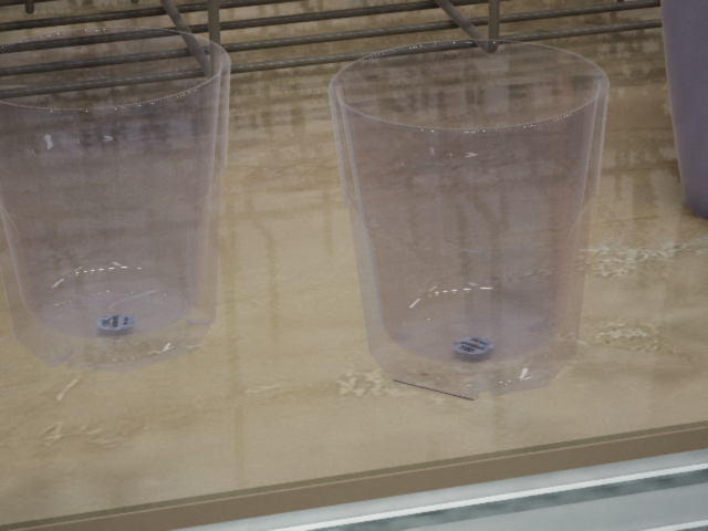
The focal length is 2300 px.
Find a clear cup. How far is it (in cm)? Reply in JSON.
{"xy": [84, 103], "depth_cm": 74.5}
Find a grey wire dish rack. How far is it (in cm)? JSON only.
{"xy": [491, 22], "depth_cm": 87.2}
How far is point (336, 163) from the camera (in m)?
0.874
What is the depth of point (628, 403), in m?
0.680
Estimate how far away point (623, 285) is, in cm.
76.0
